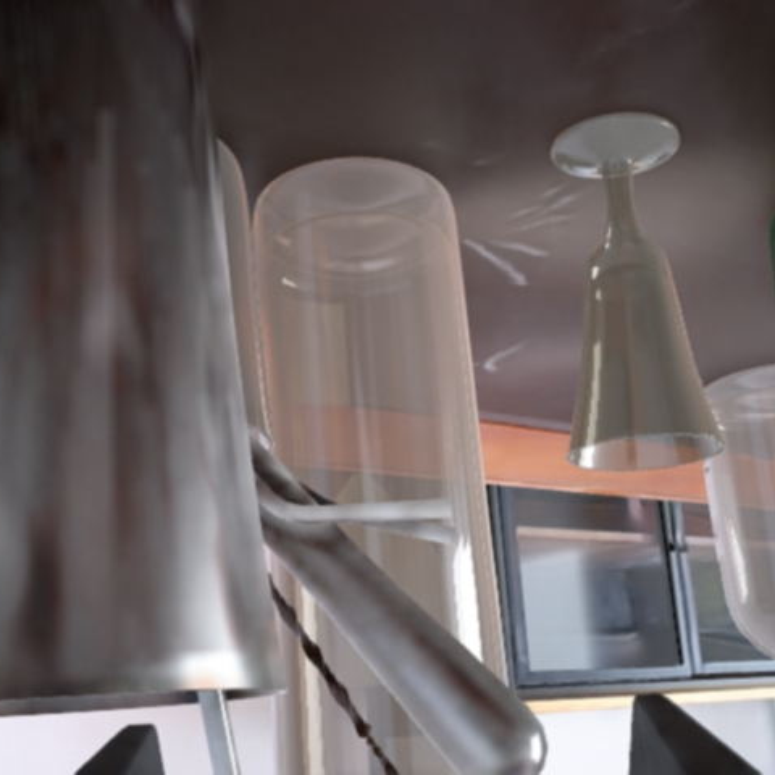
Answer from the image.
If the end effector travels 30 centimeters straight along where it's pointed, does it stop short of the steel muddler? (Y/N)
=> N
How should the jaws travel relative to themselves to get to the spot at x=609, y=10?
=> Right: 6.2 centimeters, then up: 4.8 centimeters, then forward: 22.0 centimeters
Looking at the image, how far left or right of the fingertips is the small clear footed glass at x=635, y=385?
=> Right: 7.4 centimeters
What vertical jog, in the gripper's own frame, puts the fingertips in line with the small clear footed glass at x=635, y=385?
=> Down: 5.3 centimeters
